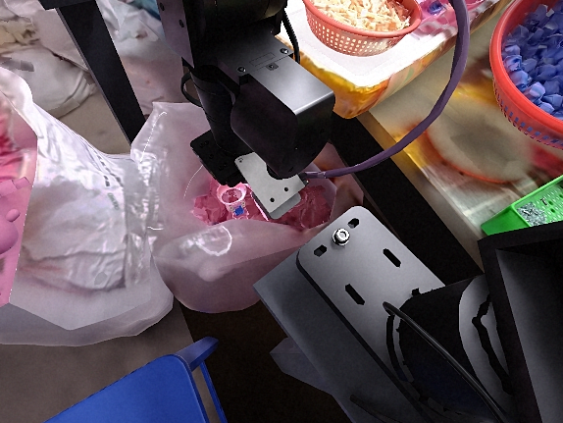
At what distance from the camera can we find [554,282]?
4.52 inches

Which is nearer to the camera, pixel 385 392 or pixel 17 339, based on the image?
pixel 385 392

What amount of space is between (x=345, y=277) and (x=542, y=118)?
0.266 m

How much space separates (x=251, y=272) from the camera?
0.447 m

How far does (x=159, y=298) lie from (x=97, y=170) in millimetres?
319

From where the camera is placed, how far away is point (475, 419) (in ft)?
0.473

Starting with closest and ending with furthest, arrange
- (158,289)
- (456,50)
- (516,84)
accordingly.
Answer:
1. (456,50)
2. (516,84)
3. (158,289)

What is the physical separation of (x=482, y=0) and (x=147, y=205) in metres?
0.524

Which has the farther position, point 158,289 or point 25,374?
point 25,374

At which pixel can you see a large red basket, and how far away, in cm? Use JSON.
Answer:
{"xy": [522, 108], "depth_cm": 27.4}

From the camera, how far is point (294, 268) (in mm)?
210

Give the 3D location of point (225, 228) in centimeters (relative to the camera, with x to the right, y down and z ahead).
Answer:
(-9.5, 2.7, 44.5)

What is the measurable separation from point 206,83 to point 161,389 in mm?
386

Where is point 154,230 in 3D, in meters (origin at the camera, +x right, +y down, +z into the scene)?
(-0.195, 0.028, 0.408)

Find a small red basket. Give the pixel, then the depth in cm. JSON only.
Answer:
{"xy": [409, 5], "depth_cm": 31.8}

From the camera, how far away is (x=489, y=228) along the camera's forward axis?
259 mm

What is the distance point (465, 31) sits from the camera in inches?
6.64

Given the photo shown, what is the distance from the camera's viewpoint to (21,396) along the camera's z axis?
2.087ft

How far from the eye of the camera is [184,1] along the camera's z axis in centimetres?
14.4
